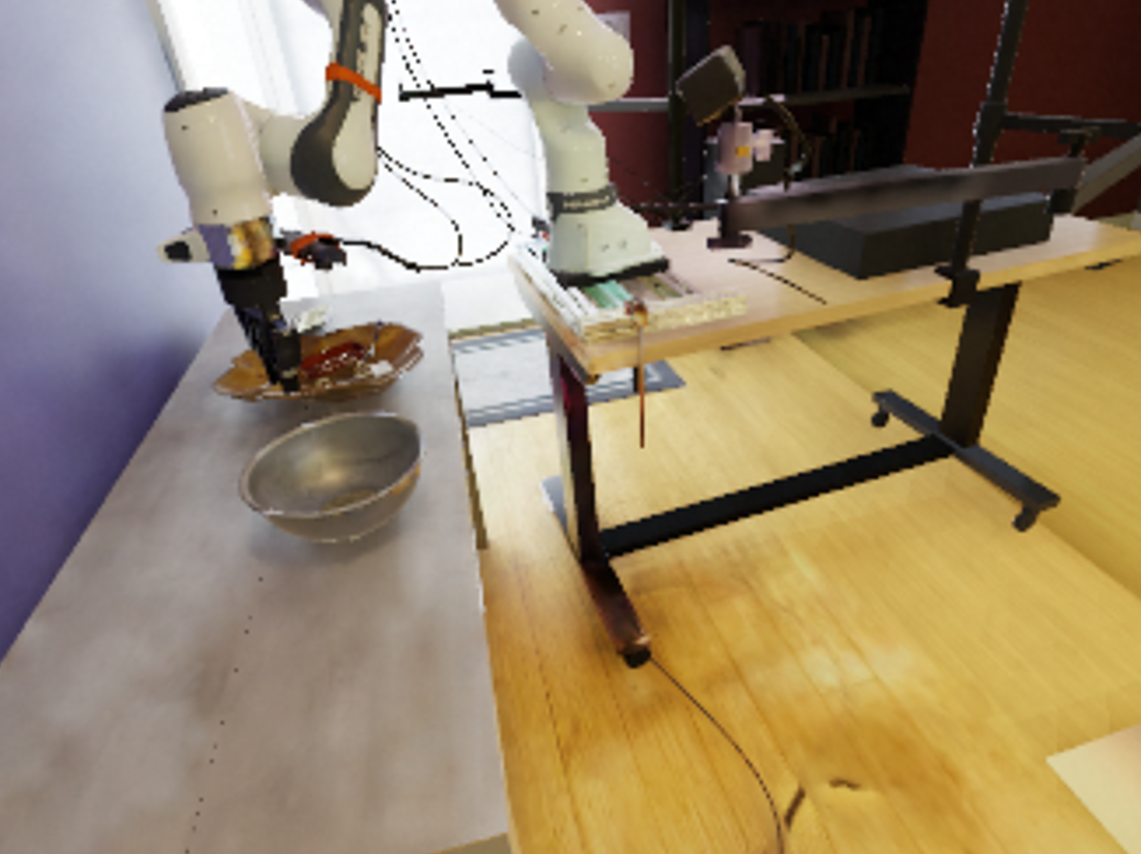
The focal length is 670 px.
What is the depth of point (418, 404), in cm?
100.1
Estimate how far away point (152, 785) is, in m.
0.514
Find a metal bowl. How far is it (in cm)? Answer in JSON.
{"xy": [383, 460], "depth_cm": 82.3}
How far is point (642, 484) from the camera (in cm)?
202.6
